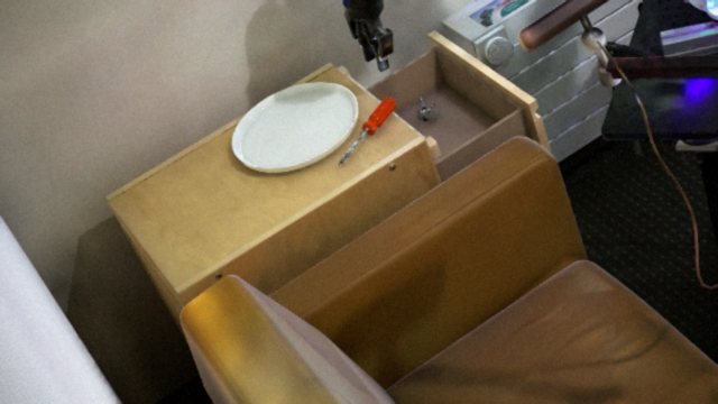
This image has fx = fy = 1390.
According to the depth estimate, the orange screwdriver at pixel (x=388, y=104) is 2.7 meters from the camera.
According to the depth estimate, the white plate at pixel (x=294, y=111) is 2.8 meters from the camera.
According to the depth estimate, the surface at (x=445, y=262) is 2.5 meters from the camera.
